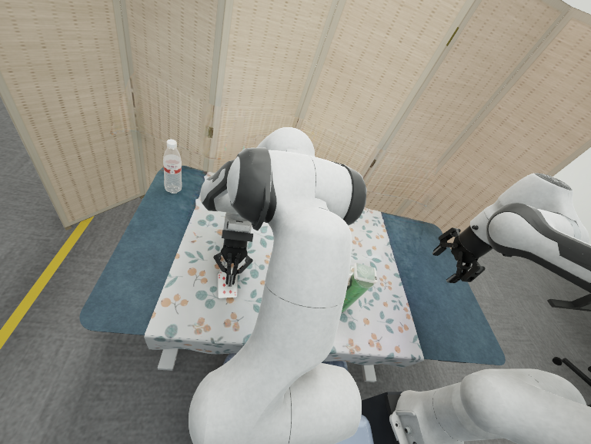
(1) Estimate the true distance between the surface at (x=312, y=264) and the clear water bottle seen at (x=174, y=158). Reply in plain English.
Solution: My estimate is 81.3 centimetres.
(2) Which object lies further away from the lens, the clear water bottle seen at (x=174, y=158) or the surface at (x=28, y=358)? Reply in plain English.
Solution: The surface at (x=28, y=358) is the more distant one.
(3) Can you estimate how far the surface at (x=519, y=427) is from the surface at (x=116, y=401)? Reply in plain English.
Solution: I'd say 143.4 centimetres.
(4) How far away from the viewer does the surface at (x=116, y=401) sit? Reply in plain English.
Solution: The surface at (x=116, y=401) sits about 115.2 centimetres away.
